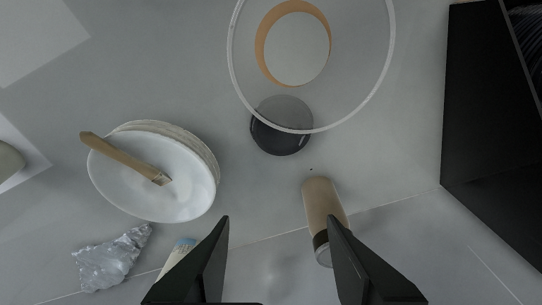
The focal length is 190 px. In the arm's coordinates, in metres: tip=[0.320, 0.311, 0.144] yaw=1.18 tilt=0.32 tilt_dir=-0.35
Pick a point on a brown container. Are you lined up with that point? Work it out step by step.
Brown container: at (318, 207)
Going straight down, the gripper lands at: (274, 152)
Offset right in the image ≈ 0.061 m
Offset up in the image ≈ -0.059 m
Image right, in the arm's axes = (cos(yaw), sin(yaw)) = (cos(1.18), sin(1.18)) = (0.381, 0.925)
Image up, in the arm's axes = (-sin(yaw), cos(yaw)) = (-0.925, 0.381)
Move = offset right × image right + offset up × image up = 0.061 × (0.381, 0.925) + (-0.059) × (-0.925, 0.381) = (0.078, 0.034) m
New position = tip + move = (0.320, 0.311) + (0.078, 0.034) = (0.398, 0.345) m
Distance to move = √(0.078² + 0.034²) = 0.085 m
Lined up (within 0.02 m)? 0.085 ≥ 0.02, so no
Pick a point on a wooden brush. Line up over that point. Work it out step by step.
Wooden brush: at (104, 147)
Going straight down, the gripper lands at: (274, 152)
Offset right in the image ≈ -0.195 m
Offset up in the image ≈ 0.038 m
Image right, in the arm's axes = (cos(yaw), sin(yaw)) = (cos(1.18), sin(1.18)) = (0.381, 0.925)
Image up, in the arm's axes = (-sin(yaw), cos(yaw)) = (-0.925, 0.381)
Move = offset right × image right + offset up × image up = -0.195 × (0.381, 0.925) + 0.038 × (-0.925, 0.381) = (-0.109, -0.166) m
New position = tip + move = (0.320, 0.311) + (-0.109, -0.166) = (0.211, 0.145) m
Distance to move = √((-0.109)² + (-0.166)²) = 0.199 m
Lined up before the move (within 0.02 m)? 0.199 ≥ 0.02, so no
